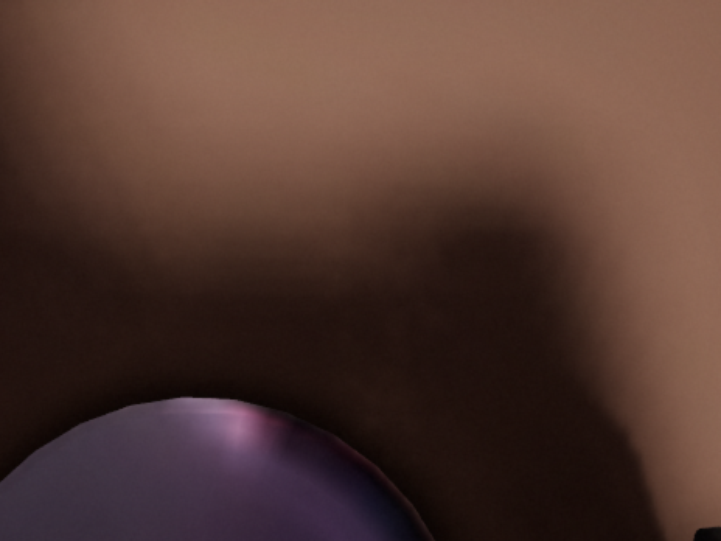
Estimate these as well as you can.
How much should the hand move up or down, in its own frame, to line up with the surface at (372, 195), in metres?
Up: 0.029 m
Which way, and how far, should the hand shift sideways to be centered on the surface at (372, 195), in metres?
Right: 0.012 m
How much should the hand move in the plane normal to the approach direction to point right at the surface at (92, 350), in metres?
Left: 0.021 m, up: 0.015 m
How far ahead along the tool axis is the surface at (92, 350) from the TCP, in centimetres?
2.3 cm
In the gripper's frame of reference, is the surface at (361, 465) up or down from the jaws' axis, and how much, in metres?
Up: 0.012 m
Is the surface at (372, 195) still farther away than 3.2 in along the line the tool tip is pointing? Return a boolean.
False
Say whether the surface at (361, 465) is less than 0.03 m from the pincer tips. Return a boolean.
True
